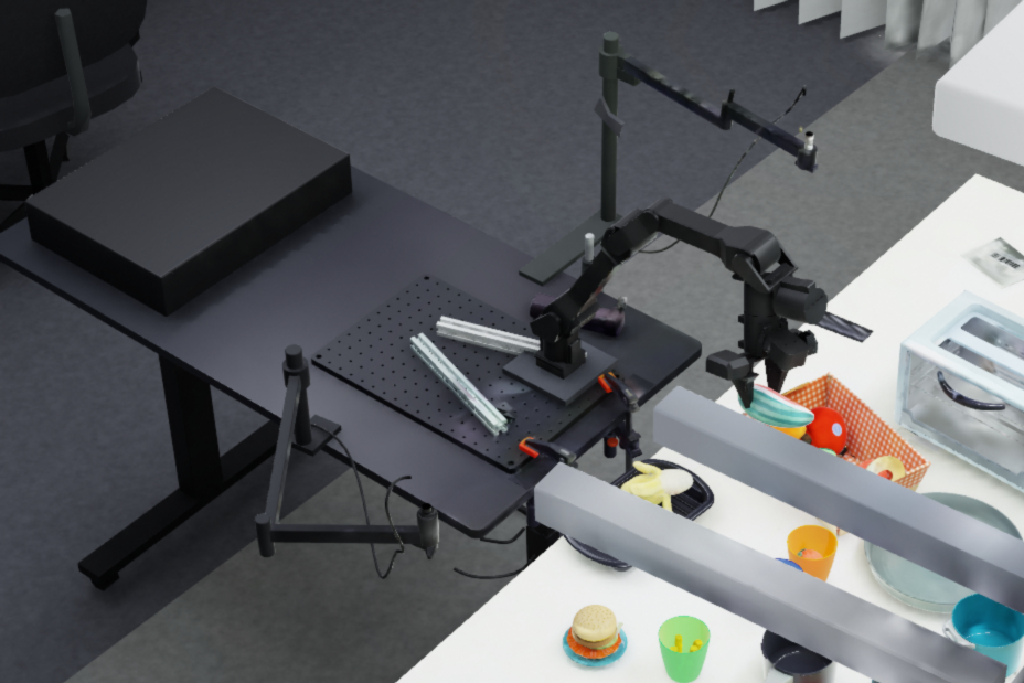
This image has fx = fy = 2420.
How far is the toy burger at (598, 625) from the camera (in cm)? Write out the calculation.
Actual span ≈ 8.1 cm
Edges: (586, 657), (606, 607)
Span in pixels = sqrt((606 - 586)^2 + (657 - 607)^2) = 54 px
Distance from the camera = focal length * actual span / span in pixels = 2420 * 8.1 / 54 = 363.0 cm
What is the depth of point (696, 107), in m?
4.120
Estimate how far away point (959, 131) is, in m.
2.052
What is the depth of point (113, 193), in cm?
439.7
